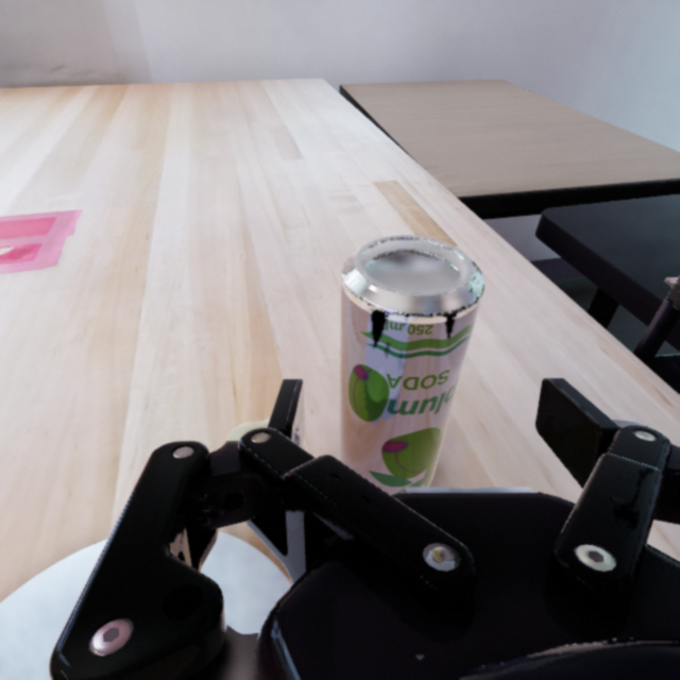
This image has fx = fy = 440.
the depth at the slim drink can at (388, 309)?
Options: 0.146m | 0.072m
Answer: 0.146m
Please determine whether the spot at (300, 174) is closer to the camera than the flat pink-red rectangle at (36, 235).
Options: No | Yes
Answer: No
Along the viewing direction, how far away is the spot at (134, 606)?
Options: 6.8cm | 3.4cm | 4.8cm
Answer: 6.8cm
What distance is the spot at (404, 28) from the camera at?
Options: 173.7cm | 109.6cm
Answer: 109.6cm
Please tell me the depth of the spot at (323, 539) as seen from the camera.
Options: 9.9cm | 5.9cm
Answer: 9.9cm
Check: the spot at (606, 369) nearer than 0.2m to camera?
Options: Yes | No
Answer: No
